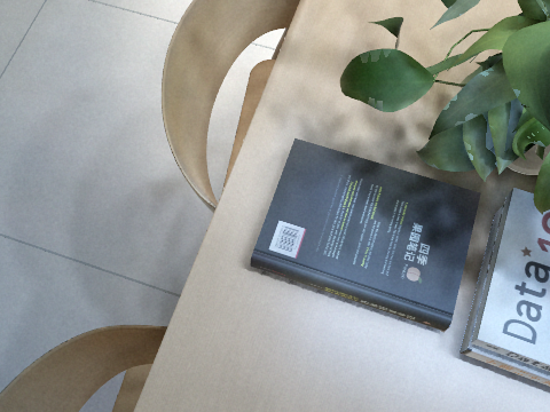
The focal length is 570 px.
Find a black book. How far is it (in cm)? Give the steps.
Pixel: (394, 255)
Opposite edges: (272, 199), (465, 263)
Size in the image = sqrt((465 - 272)**2 + (263 - 199)**2) = 203 px
True size ~ 24.1 cm
Depth = focal length * true size / size in the image = 570 * 24.1 / 203 = 67.7 cm
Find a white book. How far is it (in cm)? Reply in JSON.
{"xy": [474, 353], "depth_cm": 63.5}
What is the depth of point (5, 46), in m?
1.77
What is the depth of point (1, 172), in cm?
160.7
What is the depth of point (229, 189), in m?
0.75
